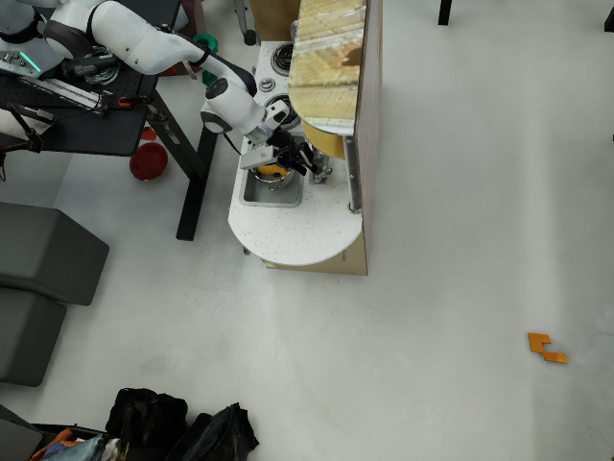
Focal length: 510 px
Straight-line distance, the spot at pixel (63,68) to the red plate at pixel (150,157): 0.77m.
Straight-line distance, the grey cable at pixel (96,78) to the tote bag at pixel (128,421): 1.00m.
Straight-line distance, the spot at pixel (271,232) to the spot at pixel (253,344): 0.63m.
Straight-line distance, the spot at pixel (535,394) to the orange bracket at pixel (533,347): 0.15m.
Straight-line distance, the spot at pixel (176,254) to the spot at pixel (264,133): 0.97m.
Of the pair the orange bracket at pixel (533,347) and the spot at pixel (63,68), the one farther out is the orange bracket at pixel (533,347).
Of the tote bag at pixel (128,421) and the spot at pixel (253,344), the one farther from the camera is the spot at pixel (253,344).
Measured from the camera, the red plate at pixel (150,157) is 2.26m away.
